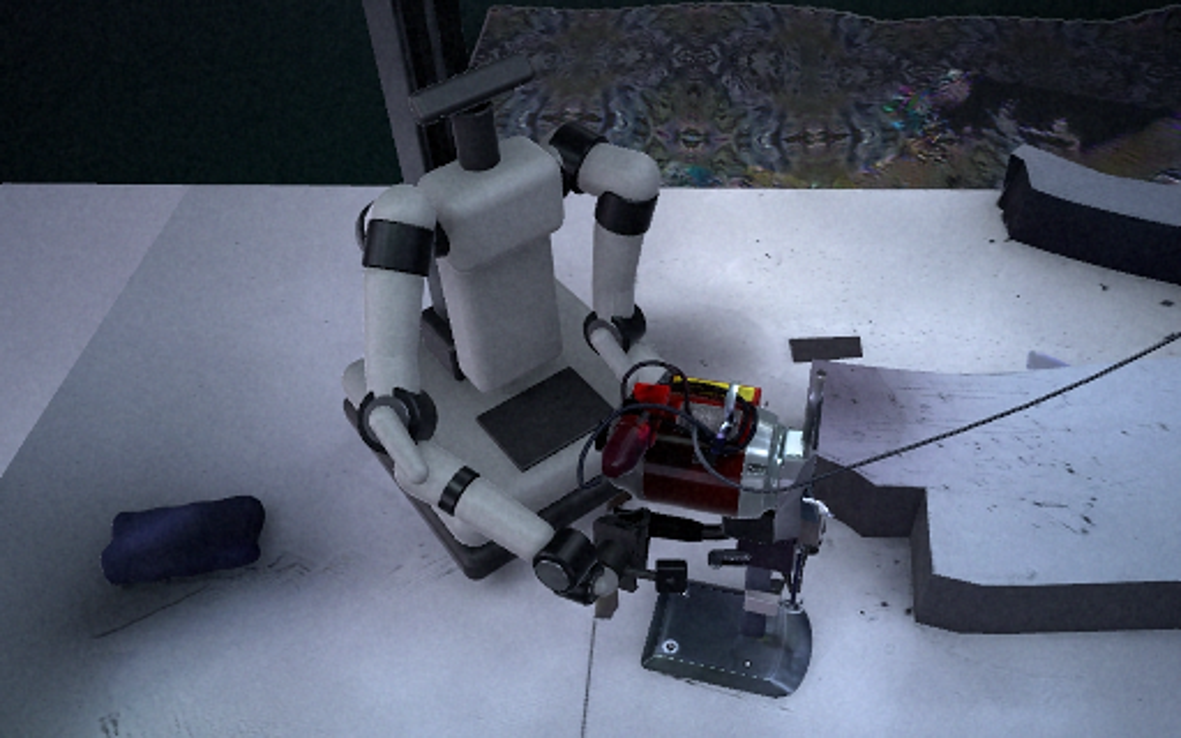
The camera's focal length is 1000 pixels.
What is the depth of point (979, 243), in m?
2.259
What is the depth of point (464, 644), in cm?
162.5
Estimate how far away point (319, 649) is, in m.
1.635
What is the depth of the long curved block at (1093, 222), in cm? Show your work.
Real span ≈ 19.2 cm
Endpoints: (1083, 262), (1106, 175)
Span in the image = √((1106 − 1083)² + (262 − 175)²) = 90 px
Depth = focal length × real span / span in the image = 1000 × 19.2 / 90 = 213.3 cm
